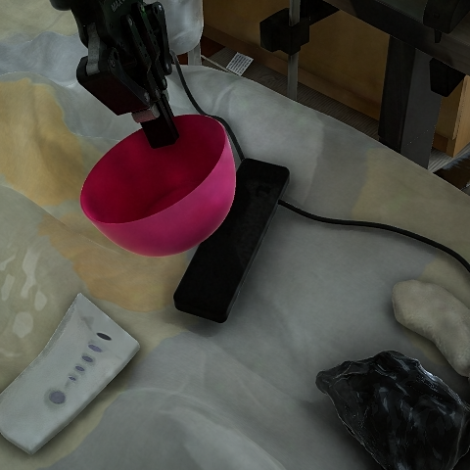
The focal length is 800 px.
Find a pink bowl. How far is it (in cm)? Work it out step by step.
Pixel: (176, 185)
Opposite edges: (88, 219), (233, 162)
Size in pixels = √((233 − 88)² + (219 − 162)²) = 156 px
Actual size ≈ 11.6 cm
Depth = focal length × actual size ÷ size in pixels = 800 × 11.6 ÷ 156 = 59.5 cm
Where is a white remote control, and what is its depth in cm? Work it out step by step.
Pixel: (68, 354)
Opposite edges: (9, 441), (111, 319)
Size in pixels = √((111 − 9)² + (441 − 319)²) = 159 px
Actual size ≈ 11.9 cm
Depth = focal length × actual size ÷ size in pixels = 800 × 11.9 ÷ 159 = 59.9 cm
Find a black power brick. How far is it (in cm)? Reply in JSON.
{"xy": [241, 233], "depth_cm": 66.4}
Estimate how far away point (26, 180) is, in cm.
78.6
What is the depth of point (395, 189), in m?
0.688
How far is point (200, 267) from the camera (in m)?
0.646
